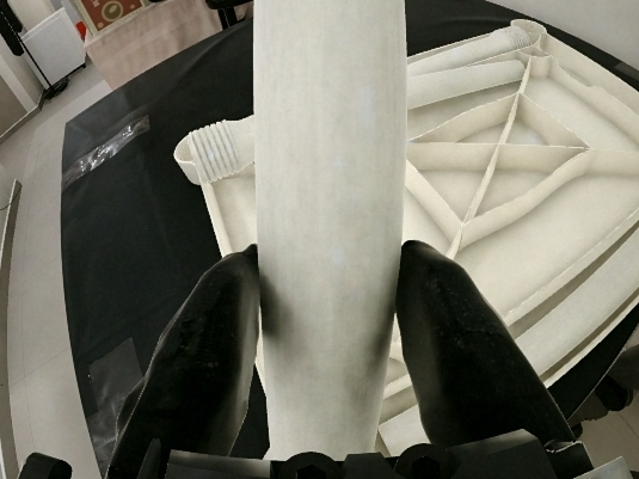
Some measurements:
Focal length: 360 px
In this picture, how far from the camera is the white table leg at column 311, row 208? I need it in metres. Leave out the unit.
0.07
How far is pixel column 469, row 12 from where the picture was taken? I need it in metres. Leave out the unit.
0.56
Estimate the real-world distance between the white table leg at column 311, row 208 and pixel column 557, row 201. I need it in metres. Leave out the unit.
0.32
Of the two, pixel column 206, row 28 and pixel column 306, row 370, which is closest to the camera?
pixel column 306, row 370
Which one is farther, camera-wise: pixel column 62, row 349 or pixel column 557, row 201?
pixel column 62, row 349
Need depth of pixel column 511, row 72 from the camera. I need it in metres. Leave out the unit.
0.38
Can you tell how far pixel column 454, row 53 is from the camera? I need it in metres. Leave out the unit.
0.39
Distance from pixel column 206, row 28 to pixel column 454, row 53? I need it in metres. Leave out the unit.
1.41
